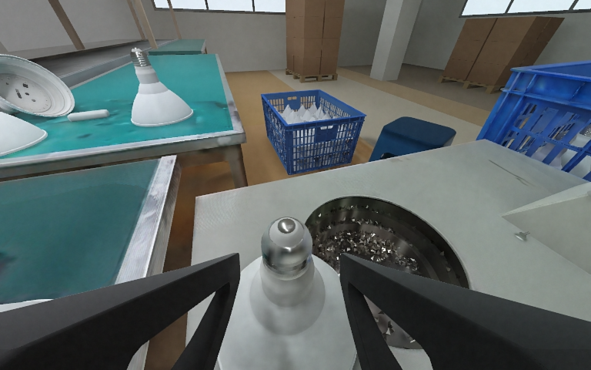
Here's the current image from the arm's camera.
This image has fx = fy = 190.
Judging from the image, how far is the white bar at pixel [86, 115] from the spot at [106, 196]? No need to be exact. 35 cm
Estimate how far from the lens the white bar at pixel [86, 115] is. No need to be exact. 40 cm
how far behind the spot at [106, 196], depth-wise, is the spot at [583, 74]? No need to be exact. 27 cm
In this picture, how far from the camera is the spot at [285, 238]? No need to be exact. 9 cm
